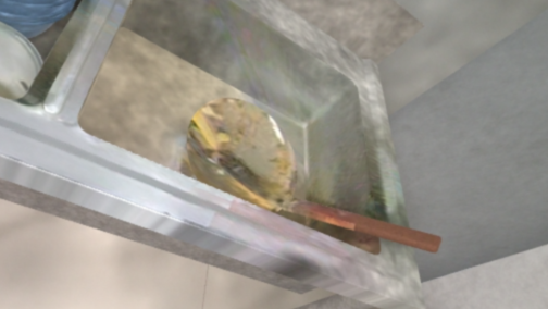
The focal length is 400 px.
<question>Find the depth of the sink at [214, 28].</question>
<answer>roughly 31.5 in</answer>
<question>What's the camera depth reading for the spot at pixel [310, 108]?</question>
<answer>roughly 38.2 in</answer>
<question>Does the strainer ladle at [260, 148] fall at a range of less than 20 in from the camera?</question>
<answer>no</answer>
